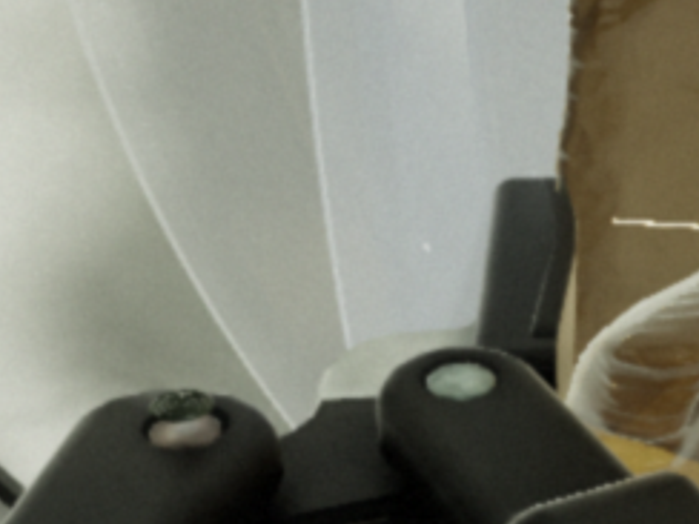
* **viewer distance to the spot at pixel 207,468:** 109 mm
* **depth of the spot at pixel 176,453:** 111 mm
* **the spot at pixel 508,379 / the spot at pixel 264,473 distance:** 18 mm
